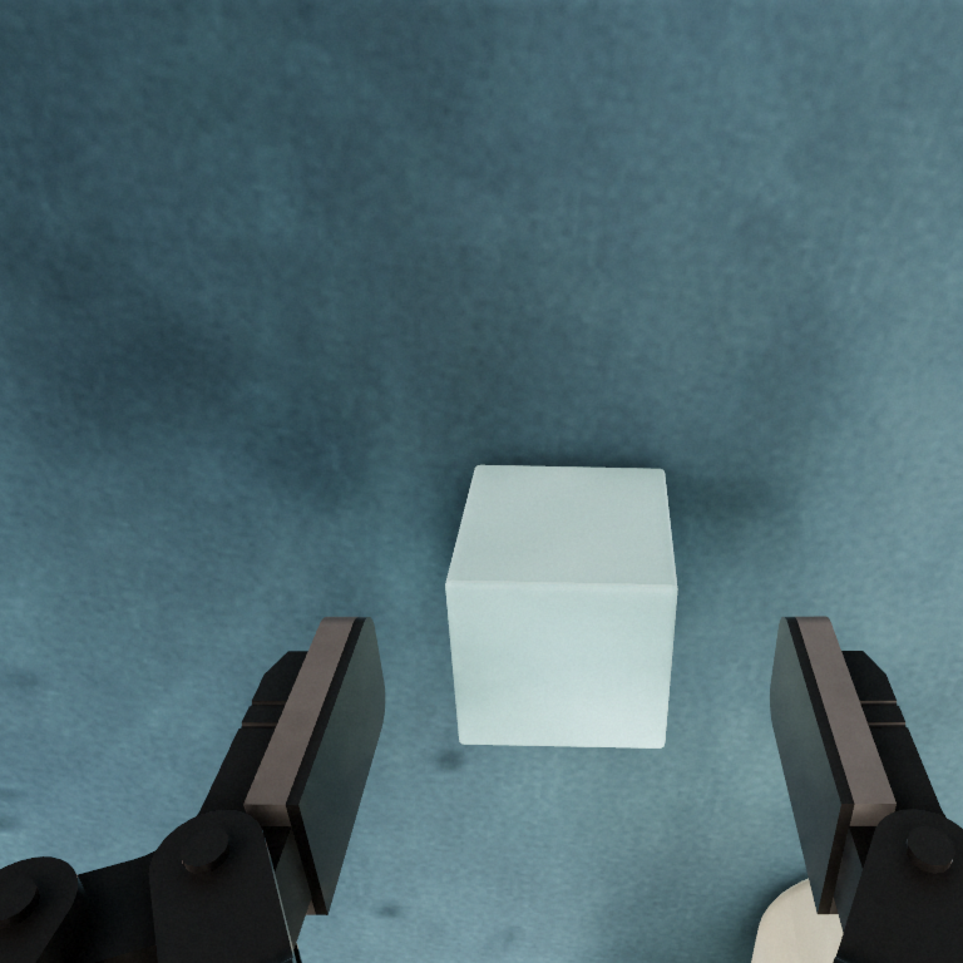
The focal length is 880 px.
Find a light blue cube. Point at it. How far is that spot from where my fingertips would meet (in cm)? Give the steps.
Where the fingertips would meet: at (577, 661), depth: about 14.1 cm
Light blue cube: at (527, 582), depth: about 13.4 cm
Forward = object depth - fingertip depth = 13.4 - 14.1 = -0.7 cm
Right of the fingertips: about -0.7 cm
Down from the fingertips: about -1.4 cm
Straight-line distance = sqrt(forward^2 + right^2 + down^2) = sqrt((-0.7)^2 + (-0.7)^2 + (-1.4)^2) = 1.7 cm
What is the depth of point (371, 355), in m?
0.154
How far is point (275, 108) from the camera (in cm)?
13.3
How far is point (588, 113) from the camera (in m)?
0.133
